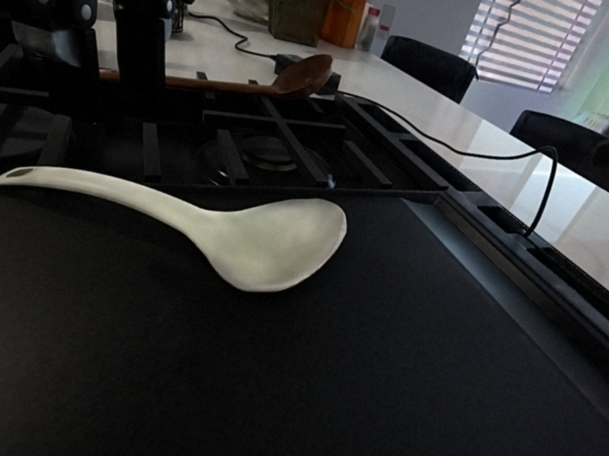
How far does the thin black cable at pixel (554, 164) lie from the point of view of this shot (centimeters)? A rough figure will do. Use a full sentence. The thin black cable at pixel (554, 164) sits 31 centimetres from the camera.
How far away does the ladle at pixel (294, 251) sit from the point where this was shot (centimeters)? A rough figure will do. Use a full sentence. The distance between the lens and the ladle at pixel (294, 251) is 21 centimetres.
If I'm looking through this camera, how far away is the green potted plant at pixel (291, 3) (centimeters)? A rough figure will do. Use a full sentence. From where the picture was taken, the green potted plant at pixel (291, 3) is about 91 centimetres away.
which is deeper the wooden spoon at pixel (303, 84) or the stove grate at pixel (235, 119)
Use a full sentence. Of the wooden spoon at pixel (303, 84) and the stove grate at pixel (235, 119), the one farther from the camera is the wooden spoon.
Which is further off, the spot at pixel (458, 421) or the container at pixel (367, 33)? Use a full sentence. In this photo, of the spot at pixel (458, 421) and the container at pixel (367, 33), the more distant one is the container at pixel (367, 33).
The thin black cable at pixel (554, 164) to the stove grate at pixel (235, 119), how far (centimeters)? A rough figure will do. Use a full sentence. A straight line from the thin black cable at pixel (554, 164) to the stove grate at pixel (235, 119) would be 28 centimetres long.
Which is the more distant of the spot at pixel (368, 387) and the spot at pixel (203, 151)? Use a full sentence. Depth comparison of the spot at pixel (368, 387) and the spot at pixel (203, 151): the farther is the spot at pixel (203, 151).
